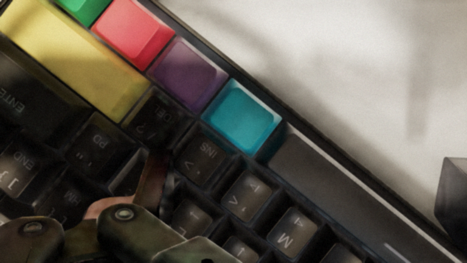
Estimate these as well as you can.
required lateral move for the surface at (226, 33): Left
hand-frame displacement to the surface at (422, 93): 5.1 centimeters to the right, 1.7 centimeters up and 2.9 centimeters forward
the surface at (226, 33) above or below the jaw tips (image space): Above
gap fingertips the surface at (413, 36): 7.1 centimeters
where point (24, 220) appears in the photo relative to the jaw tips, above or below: Below
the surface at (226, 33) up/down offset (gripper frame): 4.0 centimeters up
